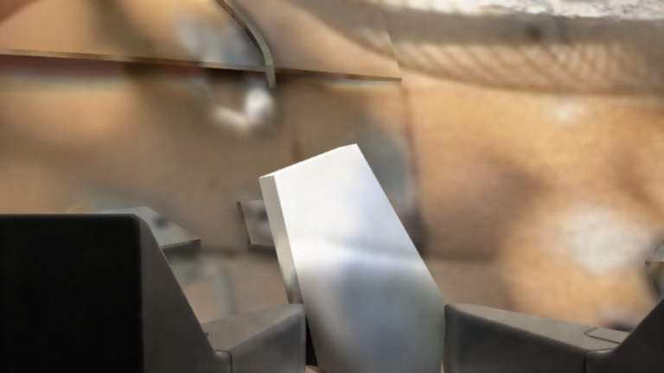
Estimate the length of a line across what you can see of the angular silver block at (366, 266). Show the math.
Actual size ≈ 2.4 cm
Opposite edges: (285, 289), (418, 252)
Size in pixels = √((418 - 285)² + (289 - 252)²) = 138 px
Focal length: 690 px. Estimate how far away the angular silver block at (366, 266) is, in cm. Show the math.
Depth = focal length × actual size / size in pixels = 690 × 2.4 / 138 = 12.0 cm
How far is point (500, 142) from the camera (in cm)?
28.8
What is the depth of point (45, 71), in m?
0.298
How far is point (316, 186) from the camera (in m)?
0.122
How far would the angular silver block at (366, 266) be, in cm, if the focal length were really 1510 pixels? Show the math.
Depth = focal length × actual size / size in pixels = 1510 × 2.4 / 138 = 26.3 cm
